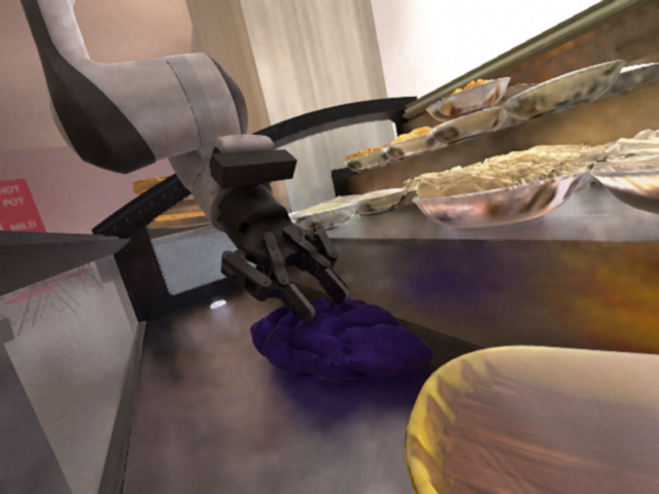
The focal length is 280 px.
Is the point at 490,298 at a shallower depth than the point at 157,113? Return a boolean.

true

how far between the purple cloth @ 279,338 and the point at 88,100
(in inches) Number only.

10.7

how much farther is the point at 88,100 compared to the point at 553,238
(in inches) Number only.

2.3

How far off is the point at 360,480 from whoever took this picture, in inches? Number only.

6.3

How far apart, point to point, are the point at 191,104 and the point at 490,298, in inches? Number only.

13.4

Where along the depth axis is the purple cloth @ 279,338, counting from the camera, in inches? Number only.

10.8

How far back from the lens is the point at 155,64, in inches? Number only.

11.1

